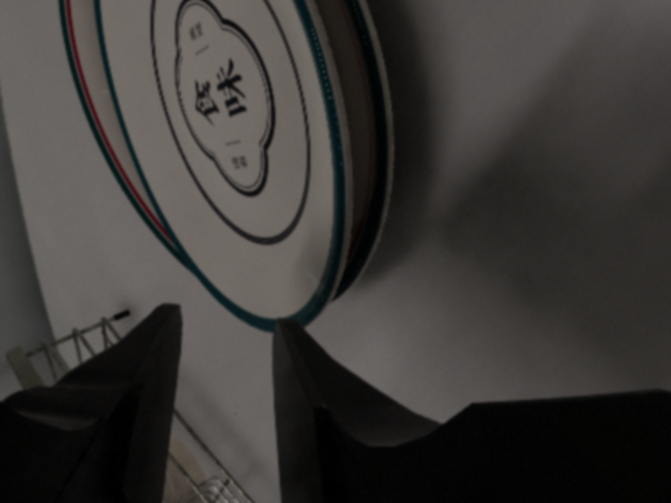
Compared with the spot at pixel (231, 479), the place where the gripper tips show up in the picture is higher.
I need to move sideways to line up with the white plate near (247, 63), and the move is 3 mm to the right.
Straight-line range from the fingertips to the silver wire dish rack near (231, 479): 311 mm.
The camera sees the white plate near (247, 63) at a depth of 179 mm.
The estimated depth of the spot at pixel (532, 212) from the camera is 151 mm.
